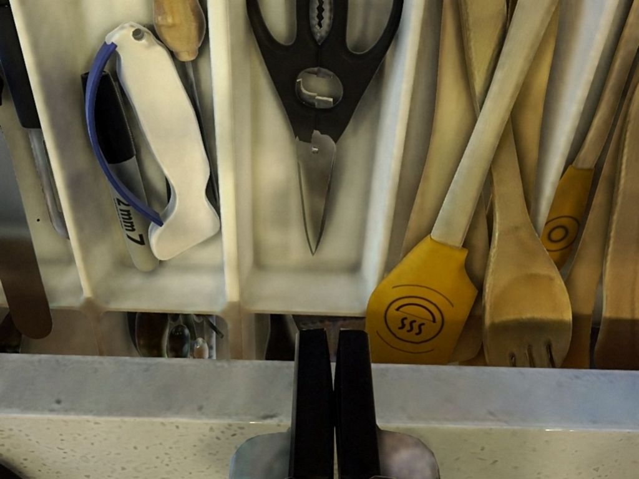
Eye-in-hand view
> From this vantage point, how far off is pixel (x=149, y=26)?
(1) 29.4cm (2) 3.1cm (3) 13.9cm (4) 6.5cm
1
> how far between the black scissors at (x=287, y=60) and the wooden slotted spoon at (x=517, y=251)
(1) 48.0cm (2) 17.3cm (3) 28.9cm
2
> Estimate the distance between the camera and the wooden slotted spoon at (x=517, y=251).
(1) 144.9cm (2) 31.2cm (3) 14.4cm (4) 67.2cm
2
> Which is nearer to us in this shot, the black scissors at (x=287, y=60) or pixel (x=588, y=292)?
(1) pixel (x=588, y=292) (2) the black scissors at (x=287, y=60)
2
